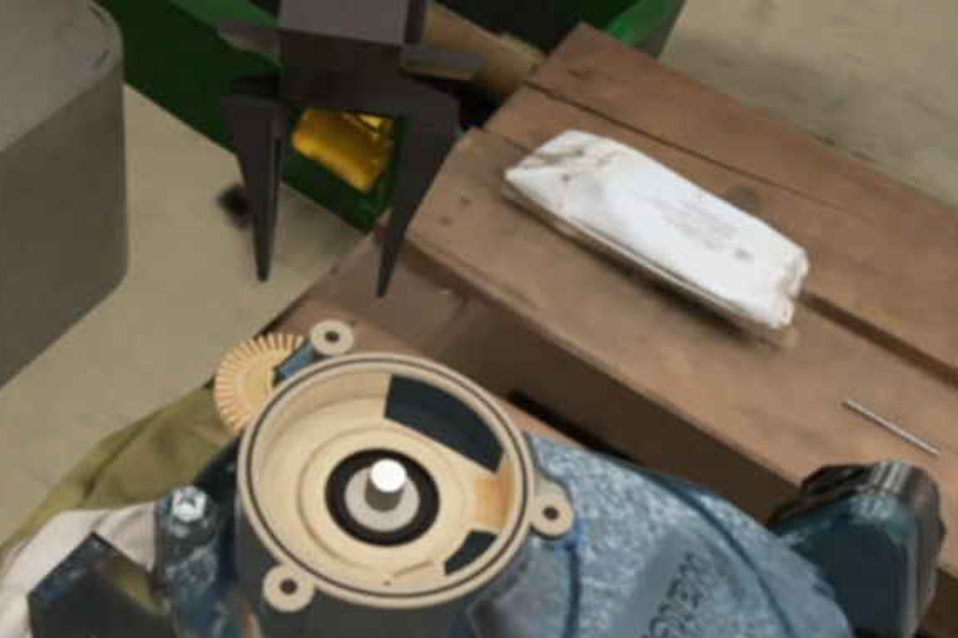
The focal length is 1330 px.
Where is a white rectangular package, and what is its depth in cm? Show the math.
Position in the image: (725, 234)
Edge pixels: (537, 149), (797, 297)
Size in the image = √((797 − 537)² + (297 − 149)²) = 299 px
Real size ≈ 14.9 cm
Depth = focal length × real size ÷ size in the image = 1330 × 14.9 ÷ 299 = 66.3 cm
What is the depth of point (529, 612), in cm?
32.7
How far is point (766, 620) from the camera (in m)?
0.335
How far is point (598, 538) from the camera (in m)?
0.343
